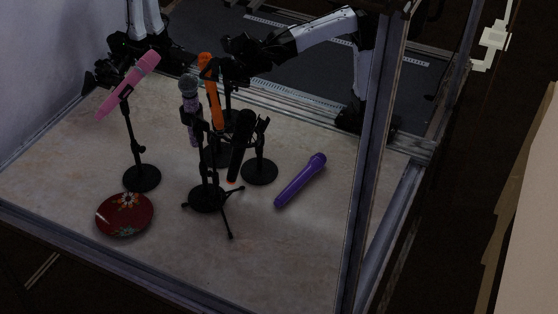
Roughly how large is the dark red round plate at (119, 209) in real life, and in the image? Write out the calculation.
Real span ≈ 16.1 cm
Edge pixels: (95, 221), (153, 207)
Span in the image = √((153 − 95)² + (221 − 207)²) = 60 px
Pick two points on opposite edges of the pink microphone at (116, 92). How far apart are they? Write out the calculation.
Real span ≈ 23.3 cm
Edge pixels: (93, 116), (157, 53)
Span in the image = √((157 − 93)² + (116 − 53)²) = 90 px
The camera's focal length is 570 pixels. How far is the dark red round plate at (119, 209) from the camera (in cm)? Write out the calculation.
Depth = focal length × real span ÷ span in the image = 570 × 16.1 ÷ 60 = 152.9 cm
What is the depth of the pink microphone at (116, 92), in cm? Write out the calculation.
Depth = focal length × real span ÷ span in the image = 570 × 23.3 ÷ 90 = 147.6 cm
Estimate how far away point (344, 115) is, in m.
1.884
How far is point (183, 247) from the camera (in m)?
1.539
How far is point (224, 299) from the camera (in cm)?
143.2
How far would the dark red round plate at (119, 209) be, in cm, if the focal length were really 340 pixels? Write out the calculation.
Depth = focal length × real span ÷ span in the image = 340 × 16.1 ÷ 60 = 91.2 cm
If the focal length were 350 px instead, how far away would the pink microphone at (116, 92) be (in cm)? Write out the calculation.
Depth = focal length × real span ÷ span in the image = 350 × 23.3 ÷ 90 = 90.6 cm
